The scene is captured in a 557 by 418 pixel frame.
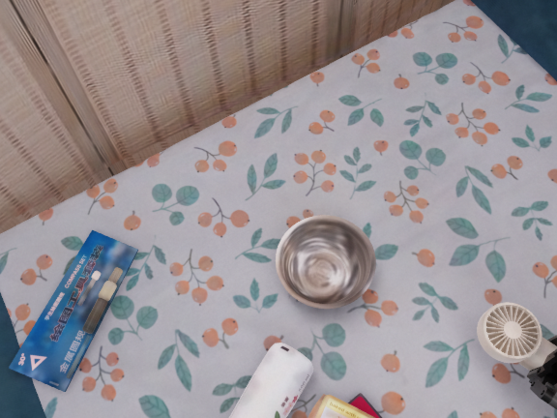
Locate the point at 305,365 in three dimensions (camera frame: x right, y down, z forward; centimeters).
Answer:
(3.2, 18.8, 67.9)

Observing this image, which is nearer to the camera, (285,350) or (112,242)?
(285,350)

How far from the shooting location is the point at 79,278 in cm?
79.2

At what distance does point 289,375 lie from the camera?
66.9cm

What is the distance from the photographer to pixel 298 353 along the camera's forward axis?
68.2 centimetres

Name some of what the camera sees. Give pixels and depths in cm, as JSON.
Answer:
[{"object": "silver metal bowl", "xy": [345, 260], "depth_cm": 79.0}, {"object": "white bottle", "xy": [277, 382], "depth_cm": 66.4}, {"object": "blue flat package", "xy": [68, 338], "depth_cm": 75.4}, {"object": "white handheld fan", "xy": [500, 329], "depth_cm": 61.6}]

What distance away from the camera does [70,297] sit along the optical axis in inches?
30.68

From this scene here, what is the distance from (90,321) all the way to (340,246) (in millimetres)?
356

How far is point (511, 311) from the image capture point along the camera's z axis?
62.4cm

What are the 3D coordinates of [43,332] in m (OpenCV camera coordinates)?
(-0.321, 0.168, 0.759)

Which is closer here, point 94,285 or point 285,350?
point 285,350

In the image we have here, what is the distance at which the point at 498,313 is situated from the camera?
0.63 meters

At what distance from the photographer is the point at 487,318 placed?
0.62 m

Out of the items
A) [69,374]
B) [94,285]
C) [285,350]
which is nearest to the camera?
[285,350]

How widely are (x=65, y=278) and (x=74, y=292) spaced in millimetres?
28

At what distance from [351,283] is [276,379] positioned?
17.9 cm

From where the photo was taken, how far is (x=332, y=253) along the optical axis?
797mm

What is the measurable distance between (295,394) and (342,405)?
5.8cm
